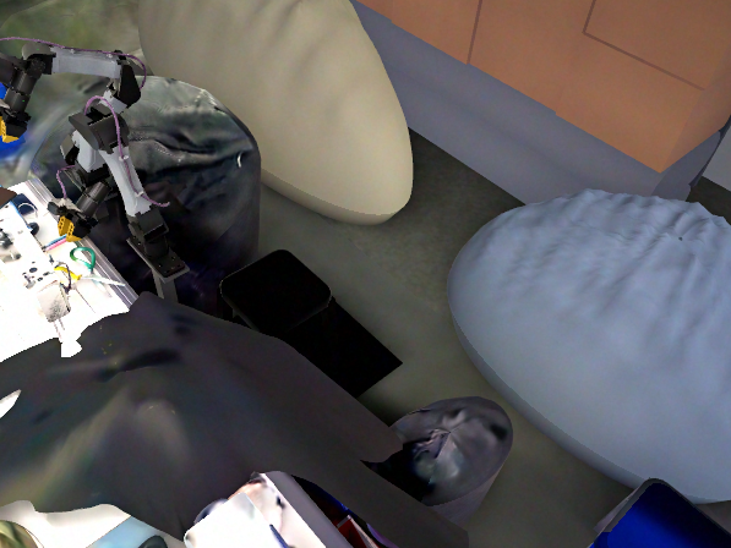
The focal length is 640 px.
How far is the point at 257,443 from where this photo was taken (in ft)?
4.84

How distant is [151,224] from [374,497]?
0.93 m

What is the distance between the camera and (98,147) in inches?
63.11

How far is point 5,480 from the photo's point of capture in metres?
1.33

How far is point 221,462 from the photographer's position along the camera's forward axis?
1421 millimetres

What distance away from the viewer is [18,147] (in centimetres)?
335.7

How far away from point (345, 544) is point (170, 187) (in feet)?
4.93

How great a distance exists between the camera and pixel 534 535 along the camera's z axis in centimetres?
214.5

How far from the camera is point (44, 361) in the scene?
1584 millimetres

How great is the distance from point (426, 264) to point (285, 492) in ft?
5.63

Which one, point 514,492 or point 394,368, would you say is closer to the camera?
point 514,492

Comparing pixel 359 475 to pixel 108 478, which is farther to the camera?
pixel 359 475

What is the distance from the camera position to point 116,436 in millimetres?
1405

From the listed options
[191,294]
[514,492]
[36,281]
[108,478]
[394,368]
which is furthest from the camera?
[394,368]

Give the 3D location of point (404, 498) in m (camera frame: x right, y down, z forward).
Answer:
(0.096, 0.550, 1.565)

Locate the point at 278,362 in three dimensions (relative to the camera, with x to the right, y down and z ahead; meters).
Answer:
(-0.247, 0.252, 1.816)

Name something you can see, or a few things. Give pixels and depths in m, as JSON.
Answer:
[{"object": "dark grey cloth", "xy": [103, 437], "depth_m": 1.398}]

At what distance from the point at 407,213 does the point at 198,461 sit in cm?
202.6
